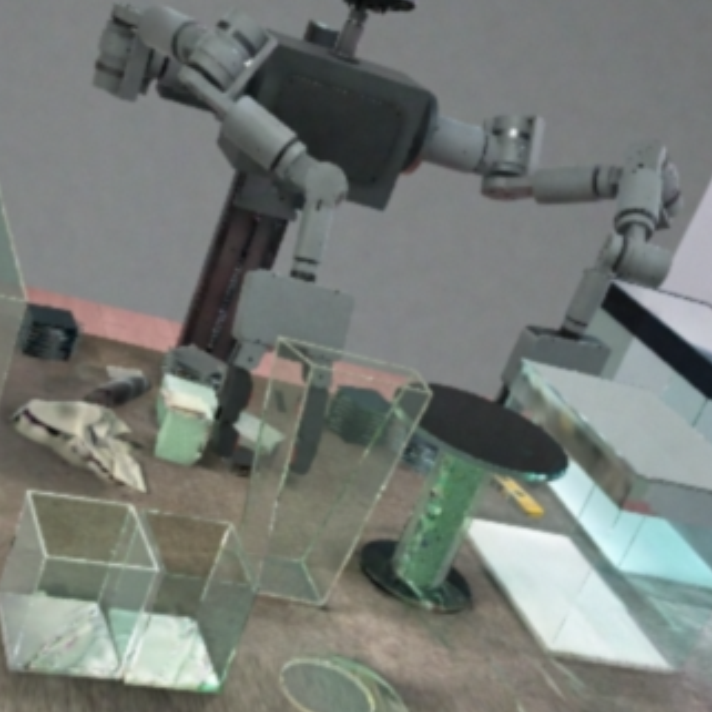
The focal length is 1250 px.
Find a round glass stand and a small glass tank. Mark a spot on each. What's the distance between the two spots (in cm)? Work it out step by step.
Round glass stand: pixel (444, 502), depth ~ 176.6 cm
Small glass tank: pixel (194, 617), depth ~ 138.9 cm
Offset across the image ~ 36.6 cm
Depth offset = 176.6 - 138.9 = 37.7 cm
Distance = sqrt(offset across the image**2 + depth offset**2) = sqrt(36.6**2 + 37.7**2) = 52.5 cm
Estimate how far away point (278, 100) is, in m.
2.292
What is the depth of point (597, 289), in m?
2.118
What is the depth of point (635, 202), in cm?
214.7
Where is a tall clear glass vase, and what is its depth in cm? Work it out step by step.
Location: (340, 477)
Edges: (296, 601), (357, 355)
Span in pixels = sqrt((357 - 296)**2 + (601 - 355)**2) = 253 px
Actual span ~ 34.2 cm
Distance = focal length * actual span / span in pixels = 1250 * 34.2 / 253 = 169.0 cm
